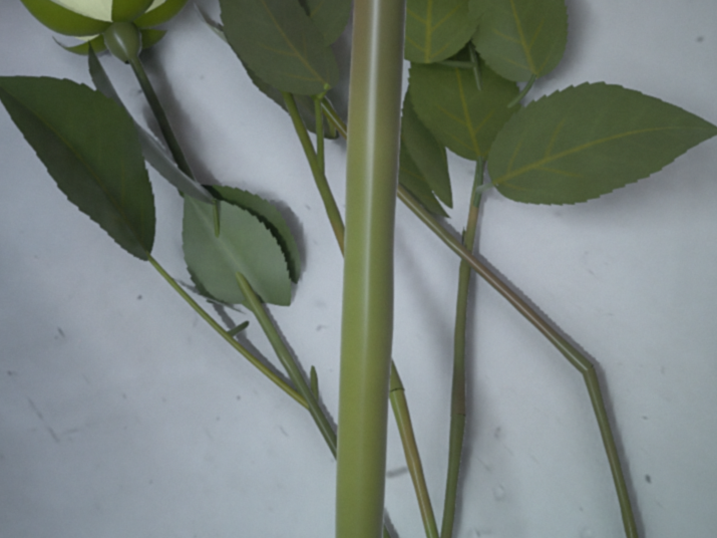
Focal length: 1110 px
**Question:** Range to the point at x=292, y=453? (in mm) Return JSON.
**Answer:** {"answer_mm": 323}

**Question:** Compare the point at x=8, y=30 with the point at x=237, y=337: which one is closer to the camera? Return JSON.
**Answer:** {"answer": "point at x=237, y=337"}

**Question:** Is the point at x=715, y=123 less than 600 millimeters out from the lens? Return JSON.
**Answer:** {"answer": true}

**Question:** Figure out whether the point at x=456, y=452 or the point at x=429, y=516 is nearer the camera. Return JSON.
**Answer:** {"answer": "point at x=429, y=516"}

